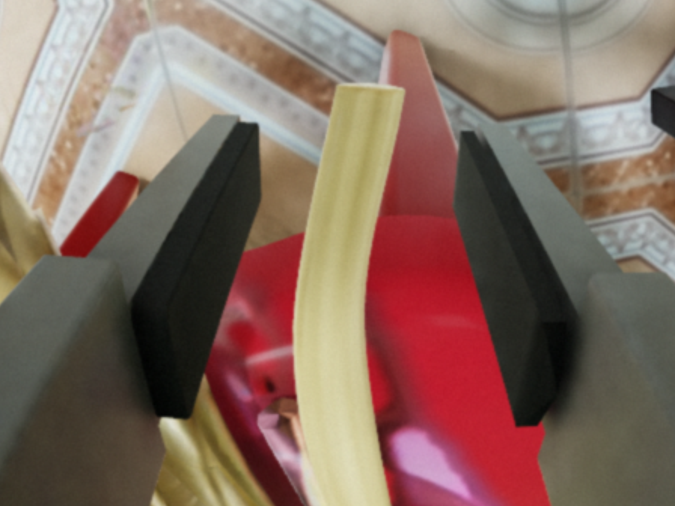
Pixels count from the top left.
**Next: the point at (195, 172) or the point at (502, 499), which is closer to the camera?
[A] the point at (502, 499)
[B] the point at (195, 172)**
[B] the point at (195, 172)

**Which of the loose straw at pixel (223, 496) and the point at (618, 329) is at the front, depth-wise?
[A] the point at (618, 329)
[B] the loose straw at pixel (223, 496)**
[A] the point at (618, 329)

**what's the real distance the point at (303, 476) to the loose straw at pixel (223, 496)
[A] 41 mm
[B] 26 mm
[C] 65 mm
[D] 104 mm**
[B] 26 mm

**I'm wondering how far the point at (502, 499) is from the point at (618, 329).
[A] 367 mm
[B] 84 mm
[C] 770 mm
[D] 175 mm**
[D] 175 mm

